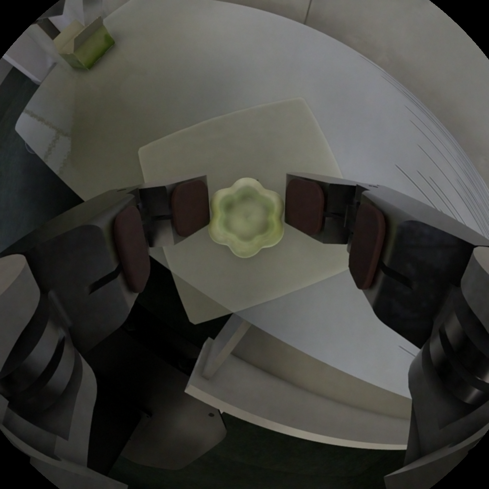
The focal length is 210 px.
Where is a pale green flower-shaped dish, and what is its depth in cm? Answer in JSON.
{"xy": [236, 225], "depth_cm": 14.6}
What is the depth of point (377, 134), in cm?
16.2
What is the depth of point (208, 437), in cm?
34.7
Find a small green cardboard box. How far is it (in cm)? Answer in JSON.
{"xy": [87, 63], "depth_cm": 15.1}
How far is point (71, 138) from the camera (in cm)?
16.3
